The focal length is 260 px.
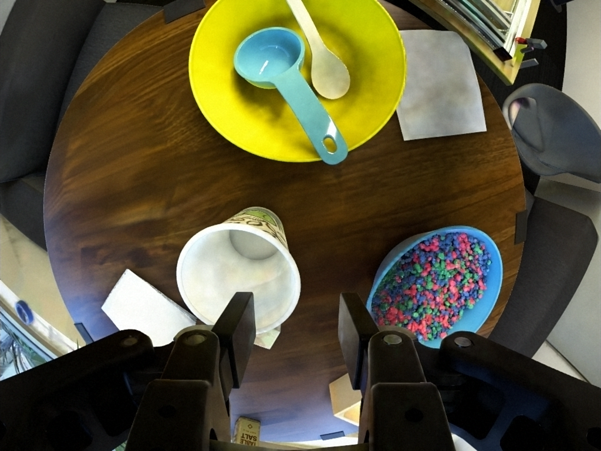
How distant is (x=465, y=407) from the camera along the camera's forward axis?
51 millimetres

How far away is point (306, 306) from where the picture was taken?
0.309 metres

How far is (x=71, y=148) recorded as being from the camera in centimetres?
23.8

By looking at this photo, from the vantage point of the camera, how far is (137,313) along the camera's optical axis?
0.299 meters

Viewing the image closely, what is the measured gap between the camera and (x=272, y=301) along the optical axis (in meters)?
0.206

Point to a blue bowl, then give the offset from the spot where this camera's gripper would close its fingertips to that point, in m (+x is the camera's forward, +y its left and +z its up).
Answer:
(492,292), offset (0.141, -0.232, -0.043)

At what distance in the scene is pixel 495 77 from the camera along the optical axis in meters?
1.137

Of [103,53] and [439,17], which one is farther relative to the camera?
[103,53]

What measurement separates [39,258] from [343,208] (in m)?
1.364

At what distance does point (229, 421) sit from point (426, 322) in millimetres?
289

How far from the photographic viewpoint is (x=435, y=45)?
21.6 centimetres

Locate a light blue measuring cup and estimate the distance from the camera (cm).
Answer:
(270, 67), 21.9 cm

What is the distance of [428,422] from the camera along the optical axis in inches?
1.05

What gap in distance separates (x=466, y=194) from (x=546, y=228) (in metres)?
1.179

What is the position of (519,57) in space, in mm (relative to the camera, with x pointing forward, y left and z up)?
(393, -557, 427)

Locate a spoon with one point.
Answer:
(332, 68)

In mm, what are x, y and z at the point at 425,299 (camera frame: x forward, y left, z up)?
(271, -146, -86)

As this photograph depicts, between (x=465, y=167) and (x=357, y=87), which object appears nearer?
(x=357, y=87)

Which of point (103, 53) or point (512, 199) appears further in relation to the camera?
point (103, 53)

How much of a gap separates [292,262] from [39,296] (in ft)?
3.762
